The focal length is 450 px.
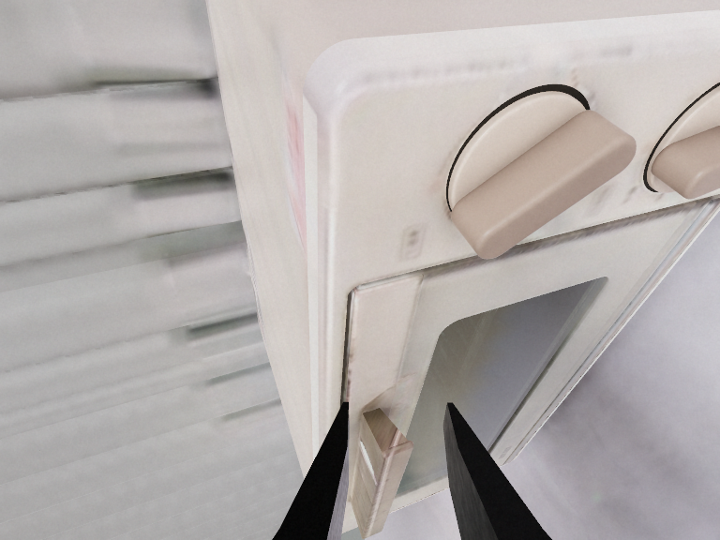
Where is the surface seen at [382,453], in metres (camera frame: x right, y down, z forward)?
(0.009, 0.074, 0.183)

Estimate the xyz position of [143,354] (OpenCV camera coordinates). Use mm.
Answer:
(-274, 108, 573)

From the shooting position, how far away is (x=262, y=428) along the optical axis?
2.793 feet

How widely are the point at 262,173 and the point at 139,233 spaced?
0.301m

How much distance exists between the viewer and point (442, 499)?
663 millimetres

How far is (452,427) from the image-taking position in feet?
0.376

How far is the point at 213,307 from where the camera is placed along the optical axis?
55.9cm

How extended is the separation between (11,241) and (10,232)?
0.012m

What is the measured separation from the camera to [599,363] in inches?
12.37

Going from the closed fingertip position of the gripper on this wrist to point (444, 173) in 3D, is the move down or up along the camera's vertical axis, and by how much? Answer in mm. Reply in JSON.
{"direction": "up", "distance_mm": 65}

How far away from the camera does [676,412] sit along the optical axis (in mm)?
266

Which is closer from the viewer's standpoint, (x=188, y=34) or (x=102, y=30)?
(x=102, y=30)

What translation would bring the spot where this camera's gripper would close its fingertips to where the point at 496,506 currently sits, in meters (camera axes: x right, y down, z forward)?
(0.018, 0.008, -0.032)

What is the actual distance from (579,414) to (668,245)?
0.195 meters

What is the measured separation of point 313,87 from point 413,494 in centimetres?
33.0

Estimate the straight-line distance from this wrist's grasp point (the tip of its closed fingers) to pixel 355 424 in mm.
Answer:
85

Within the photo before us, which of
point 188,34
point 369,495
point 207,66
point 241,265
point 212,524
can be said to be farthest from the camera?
point 212,524

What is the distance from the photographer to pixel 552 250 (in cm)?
16.3

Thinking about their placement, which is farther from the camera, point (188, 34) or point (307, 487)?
point (188, 34)

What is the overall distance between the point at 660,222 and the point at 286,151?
14.8 cm

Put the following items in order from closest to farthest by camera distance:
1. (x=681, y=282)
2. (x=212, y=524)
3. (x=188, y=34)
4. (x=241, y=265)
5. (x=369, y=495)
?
(x=369, y=495) < (x=681, y=282) < (x=188, y=34) < (x=241, y=265) < (x=212, y=524)

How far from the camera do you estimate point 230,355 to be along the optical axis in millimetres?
649

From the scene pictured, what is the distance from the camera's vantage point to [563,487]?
384 mm

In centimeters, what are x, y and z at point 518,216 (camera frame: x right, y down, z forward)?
(3.9, -1.3, 11.0)

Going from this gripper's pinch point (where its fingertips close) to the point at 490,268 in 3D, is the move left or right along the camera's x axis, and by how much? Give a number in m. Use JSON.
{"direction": "right", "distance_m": 0.035}

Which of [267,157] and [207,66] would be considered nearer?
[267,157]

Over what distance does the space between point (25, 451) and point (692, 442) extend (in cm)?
76.7
